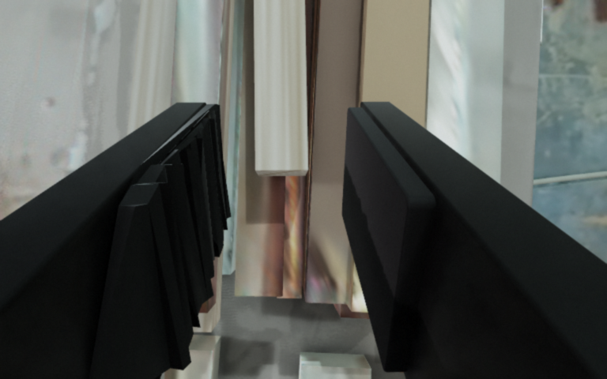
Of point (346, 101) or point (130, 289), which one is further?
point (346, 101)

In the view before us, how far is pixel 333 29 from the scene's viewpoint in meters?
0.180

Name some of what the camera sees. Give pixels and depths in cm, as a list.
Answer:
- pale slat (287, 135): 15.2 cm
- grey hose (595, 175): 110.0 cm

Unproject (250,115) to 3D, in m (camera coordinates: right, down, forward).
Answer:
(-0.025, -0.035, 0.173)

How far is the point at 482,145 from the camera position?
17.0 centimetres

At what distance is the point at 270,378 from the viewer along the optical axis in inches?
8.44

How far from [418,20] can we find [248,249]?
13.5 centimetres

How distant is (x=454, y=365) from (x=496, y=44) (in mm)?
182

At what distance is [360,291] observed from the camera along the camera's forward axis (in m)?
0.163

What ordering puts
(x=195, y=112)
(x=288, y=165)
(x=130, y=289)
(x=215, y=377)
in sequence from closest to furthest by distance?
(x=130, y=289) < (x=195, y=112) < (x=288, y=165) < (x=215, y=377)

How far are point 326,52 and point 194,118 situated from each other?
0.129 meters

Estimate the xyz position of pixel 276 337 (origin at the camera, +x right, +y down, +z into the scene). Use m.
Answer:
(-0.016, 0.088, 0.216)

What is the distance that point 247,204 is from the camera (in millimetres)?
170

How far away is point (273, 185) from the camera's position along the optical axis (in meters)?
0.171

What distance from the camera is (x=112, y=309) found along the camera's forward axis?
0.035m

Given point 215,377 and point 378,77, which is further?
point 215,377

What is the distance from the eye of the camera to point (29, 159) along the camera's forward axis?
21.7 cm

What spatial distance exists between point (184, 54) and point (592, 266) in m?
0.161
